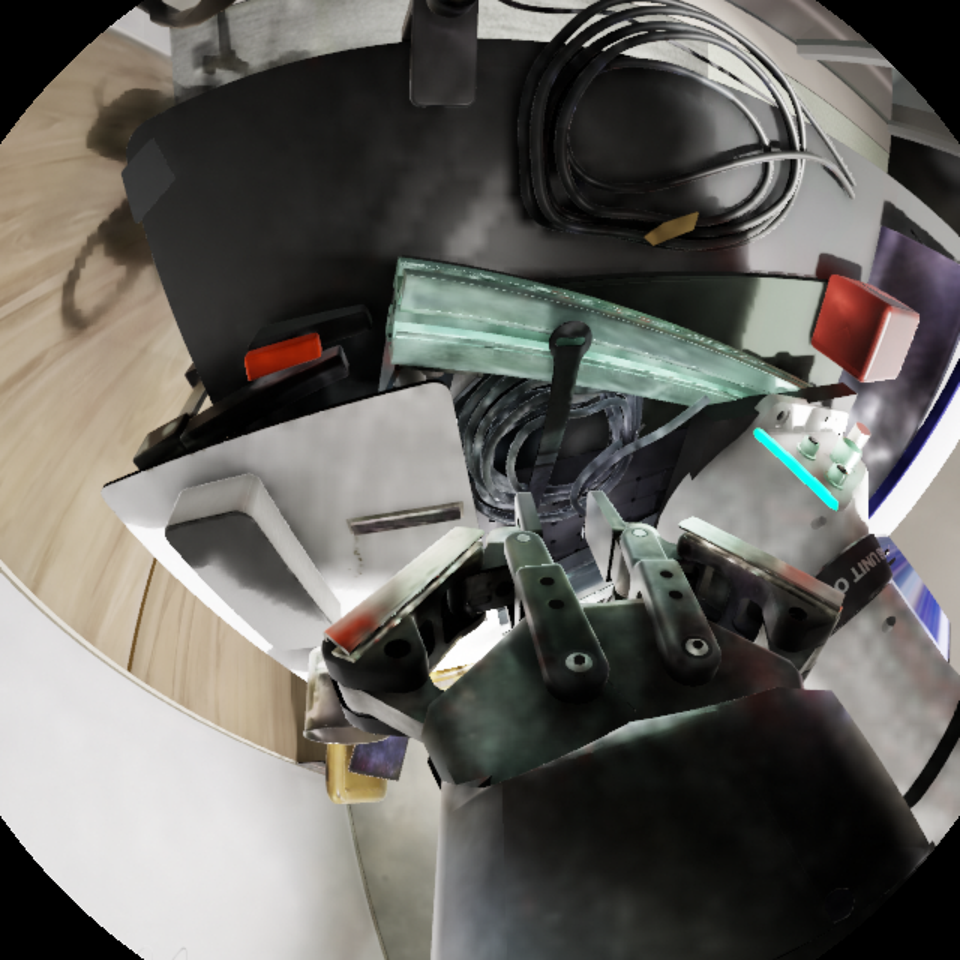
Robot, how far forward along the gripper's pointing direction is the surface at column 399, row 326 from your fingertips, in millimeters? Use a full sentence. The axial distance from the jaws to the surface at column 399, row 326 is 16 mm.
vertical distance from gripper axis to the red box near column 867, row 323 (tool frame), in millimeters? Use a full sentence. The end-effector-frame vertical offset from the gripper line to the red box near column 867, row 323 comes out to 118 mm up.
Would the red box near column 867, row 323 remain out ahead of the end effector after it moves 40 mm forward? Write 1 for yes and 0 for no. 1
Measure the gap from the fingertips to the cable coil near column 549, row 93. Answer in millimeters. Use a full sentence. The separation between the fingertips and the cable coil near column 549, row 93 measures 198 mm.
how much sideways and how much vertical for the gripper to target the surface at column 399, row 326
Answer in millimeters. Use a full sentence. The gripper is lined up with the surface at column 399, row 326 once it moves 67 mm to the left and 76 mm up.
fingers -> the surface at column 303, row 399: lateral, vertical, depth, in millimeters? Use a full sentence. The three-part move needed to put the fingertips on the surface at column 303, row 399 is 134 mm to the left, 40 mm up and 57 mm forward.
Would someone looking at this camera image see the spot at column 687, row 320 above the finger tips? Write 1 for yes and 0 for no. 1.
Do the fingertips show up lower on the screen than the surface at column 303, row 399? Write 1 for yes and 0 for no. 1.
